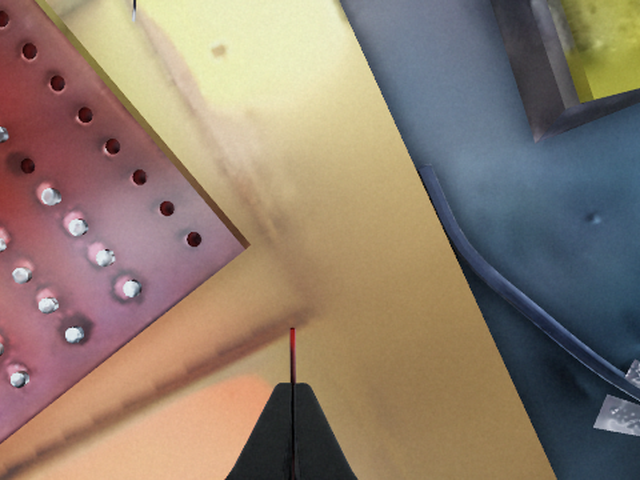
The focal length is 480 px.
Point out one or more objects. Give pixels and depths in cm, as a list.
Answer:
- power cord (494, 282): 21.7 cm

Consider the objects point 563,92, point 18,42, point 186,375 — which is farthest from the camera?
point 186,375

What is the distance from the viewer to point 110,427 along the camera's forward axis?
226 mm

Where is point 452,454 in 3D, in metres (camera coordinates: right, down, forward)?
(0.060, 0.098, 0.226)

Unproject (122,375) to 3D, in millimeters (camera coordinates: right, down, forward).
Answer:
(-95, 65, 223)

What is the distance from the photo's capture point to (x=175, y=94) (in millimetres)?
206

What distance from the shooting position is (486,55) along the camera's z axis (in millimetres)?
212

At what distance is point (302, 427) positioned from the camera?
8.3cm

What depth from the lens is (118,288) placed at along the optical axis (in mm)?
177

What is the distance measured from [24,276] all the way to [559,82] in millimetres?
219

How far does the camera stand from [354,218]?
21.2 cm

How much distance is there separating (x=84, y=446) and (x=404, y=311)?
0.552 feet

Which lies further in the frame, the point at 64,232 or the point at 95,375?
the point at 95,375

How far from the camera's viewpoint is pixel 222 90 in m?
0.205

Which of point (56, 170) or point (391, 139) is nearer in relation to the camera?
point (56, 170)

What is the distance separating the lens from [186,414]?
0.738 ft

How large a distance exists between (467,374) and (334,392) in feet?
0.197

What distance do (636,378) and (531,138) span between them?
114mm
